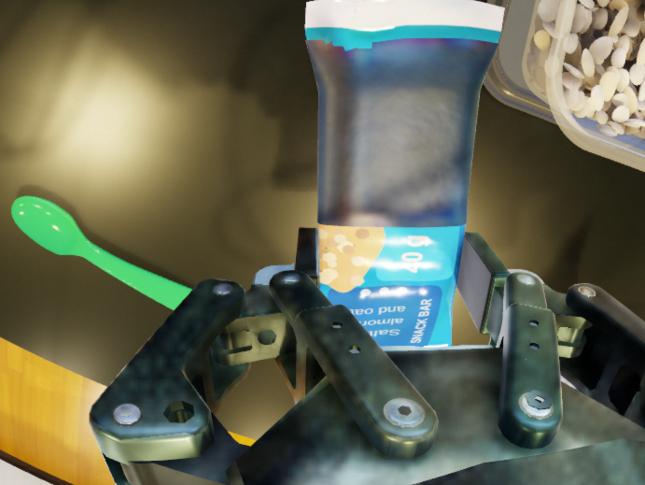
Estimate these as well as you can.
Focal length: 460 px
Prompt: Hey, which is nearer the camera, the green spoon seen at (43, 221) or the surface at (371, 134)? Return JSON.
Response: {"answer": "surface at (371, 134)"}

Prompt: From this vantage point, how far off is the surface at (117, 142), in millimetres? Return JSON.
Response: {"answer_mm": 255}

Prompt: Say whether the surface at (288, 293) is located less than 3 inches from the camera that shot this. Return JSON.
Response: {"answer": false}

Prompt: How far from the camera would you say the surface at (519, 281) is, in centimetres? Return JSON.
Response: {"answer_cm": 12}

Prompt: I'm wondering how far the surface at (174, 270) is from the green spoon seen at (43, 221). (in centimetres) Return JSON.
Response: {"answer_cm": 10}

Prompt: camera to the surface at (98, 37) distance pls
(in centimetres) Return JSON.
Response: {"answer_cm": 23}

